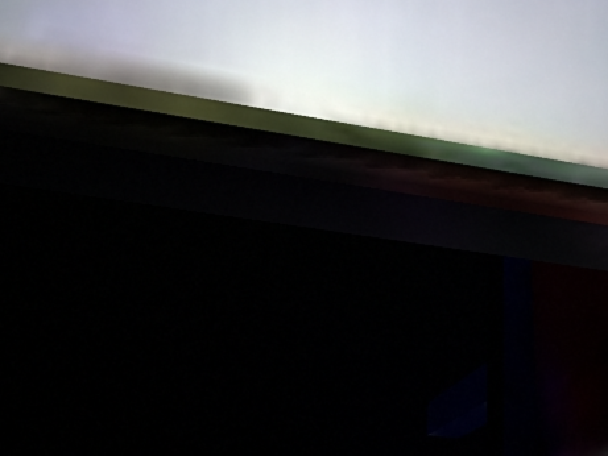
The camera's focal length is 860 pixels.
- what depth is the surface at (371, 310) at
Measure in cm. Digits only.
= 107.3
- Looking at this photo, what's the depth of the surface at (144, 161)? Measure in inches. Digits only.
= 11.8
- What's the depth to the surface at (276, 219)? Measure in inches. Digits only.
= 13.2
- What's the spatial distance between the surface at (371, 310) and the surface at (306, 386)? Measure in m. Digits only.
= 0.130
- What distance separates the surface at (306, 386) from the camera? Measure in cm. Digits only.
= 101.9
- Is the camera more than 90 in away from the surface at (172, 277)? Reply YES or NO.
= NO
